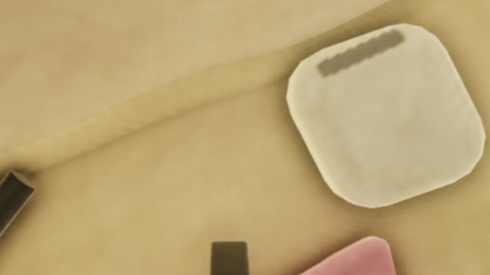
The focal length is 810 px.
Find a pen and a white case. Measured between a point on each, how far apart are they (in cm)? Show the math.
Pen: pixel (17, 194), depth ≈ 19.8 cm
White case: pixel (398, 105), depth ≈ 18.5 cm
Difference in the image plane ≈ 9.3 cm
Depth difference = 19.8 - 18.5 = 1.3 cm
Straight-line distance = √(difference in the image plane² + depth difference²) = √(9.3² + 1.3²) = 9.4 cm
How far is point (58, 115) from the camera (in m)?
0.189
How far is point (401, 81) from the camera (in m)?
0.185
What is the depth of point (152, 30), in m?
0.170
